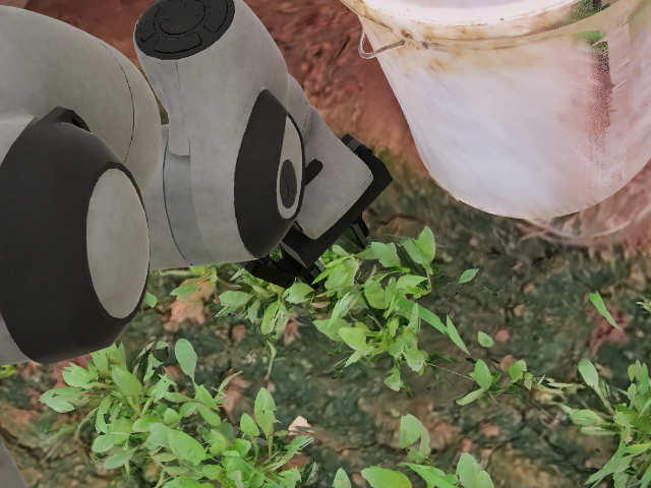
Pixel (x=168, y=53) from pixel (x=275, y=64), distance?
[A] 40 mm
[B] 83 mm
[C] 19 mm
[B] 83 mm
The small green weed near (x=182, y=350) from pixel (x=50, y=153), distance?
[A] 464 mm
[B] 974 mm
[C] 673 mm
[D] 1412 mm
[C] 673 mm
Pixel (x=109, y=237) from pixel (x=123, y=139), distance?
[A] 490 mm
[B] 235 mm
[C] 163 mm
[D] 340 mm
[C] 163 mm
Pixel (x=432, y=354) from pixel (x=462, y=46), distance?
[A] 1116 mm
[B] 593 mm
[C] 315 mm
[C] 315 mm
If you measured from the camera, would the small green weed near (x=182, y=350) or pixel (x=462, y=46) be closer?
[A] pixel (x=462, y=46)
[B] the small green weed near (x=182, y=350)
[A] pixel (x=462, y=46)
